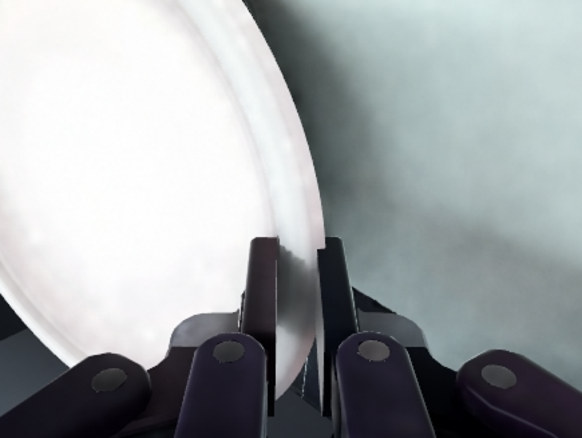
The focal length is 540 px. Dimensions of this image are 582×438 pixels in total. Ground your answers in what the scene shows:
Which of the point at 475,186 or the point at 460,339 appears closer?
the point at 475,186

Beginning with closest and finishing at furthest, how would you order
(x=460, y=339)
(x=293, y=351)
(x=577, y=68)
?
(x=293, y=351) < (x=577, y=68) < (x=460, y=339)

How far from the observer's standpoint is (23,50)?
0.169 metres

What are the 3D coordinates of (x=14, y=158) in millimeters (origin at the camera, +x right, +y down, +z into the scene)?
(-101, -22, 198)

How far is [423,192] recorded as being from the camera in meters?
0.232

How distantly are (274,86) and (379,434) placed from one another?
0.069 m

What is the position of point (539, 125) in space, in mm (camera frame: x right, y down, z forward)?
(86, -32, 189)

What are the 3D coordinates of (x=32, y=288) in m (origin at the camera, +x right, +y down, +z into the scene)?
(-0.103, 0.028, 0.216)

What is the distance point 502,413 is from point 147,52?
0.116 meters

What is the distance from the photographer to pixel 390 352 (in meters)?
0.088

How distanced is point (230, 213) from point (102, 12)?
63 mm

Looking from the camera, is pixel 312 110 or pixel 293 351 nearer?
pixel 293 351

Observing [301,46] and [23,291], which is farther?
[301,46]

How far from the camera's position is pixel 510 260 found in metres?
0.215

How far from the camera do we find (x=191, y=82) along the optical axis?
0.137 meters

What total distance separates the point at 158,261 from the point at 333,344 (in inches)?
3.66

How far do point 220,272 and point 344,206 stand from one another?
11.7 cm

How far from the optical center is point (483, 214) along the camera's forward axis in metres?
0.216

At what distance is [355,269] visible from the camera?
0.906 feet

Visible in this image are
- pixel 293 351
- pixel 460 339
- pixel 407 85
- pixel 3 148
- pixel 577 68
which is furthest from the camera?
pixel 460 339

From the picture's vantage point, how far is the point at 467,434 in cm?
8.3

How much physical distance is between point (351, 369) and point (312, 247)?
0.133 ft

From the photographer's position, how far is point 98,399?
0.258ft
